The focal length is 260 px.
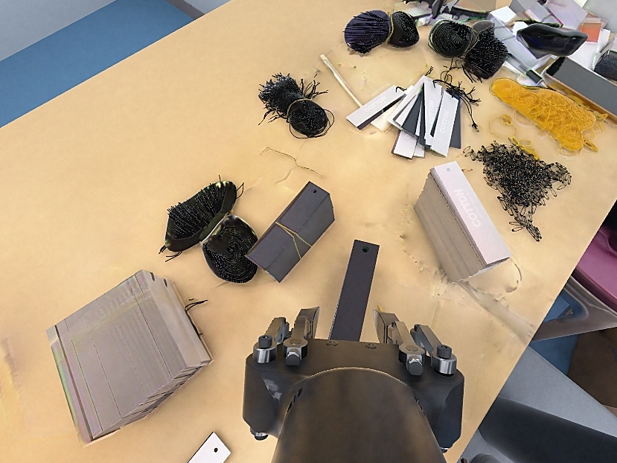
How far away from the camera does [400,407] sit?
0.066 metres

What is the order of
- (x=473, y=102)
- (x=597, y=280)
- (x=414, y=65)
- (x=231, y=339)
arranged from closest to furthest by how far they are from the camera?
(x=231, y=339) < (x=473, y=102) < (x=414, y=65) < (x=597, y=280)

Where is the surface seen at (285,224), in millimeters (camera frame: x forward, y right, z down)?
(323, -24, -9)

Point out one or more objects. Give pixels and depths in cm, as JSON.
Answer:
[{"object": "glossy black case", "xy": [539, 35], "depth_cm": 43.2}, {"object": "white tag", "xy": [456, 184], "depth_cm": 28.2}]

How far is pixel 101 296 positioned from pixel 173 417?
16.6cm

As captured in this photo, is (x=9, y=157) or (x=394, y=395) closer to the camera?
(x=394, y=395)

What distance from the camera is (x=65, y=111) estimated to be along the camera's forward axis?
1.816ft

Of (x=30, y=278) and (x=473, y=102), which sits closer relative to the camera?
(x=30, y=278)

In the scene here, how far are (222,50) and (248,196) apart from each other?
1.243ft

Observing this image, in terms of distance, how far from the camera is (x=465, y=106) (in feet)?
1.512

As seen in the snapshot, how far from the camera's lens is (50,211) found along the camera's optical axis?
463 millimetres

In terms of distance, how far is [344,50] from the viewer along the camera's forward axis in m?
0.552

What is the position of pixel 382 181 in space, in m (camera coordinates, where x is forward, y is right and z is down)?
(0.418, 0.129, -0.083)

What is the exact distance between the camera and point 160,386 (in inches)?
10.76

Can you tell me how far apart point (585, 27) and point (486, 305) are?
26.88 inches

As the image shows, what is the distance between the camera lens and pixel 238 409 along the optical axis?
31.9cm

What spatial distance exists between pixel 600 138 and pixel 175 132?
30.47 inches

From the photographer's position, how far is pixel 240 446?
0.304 m
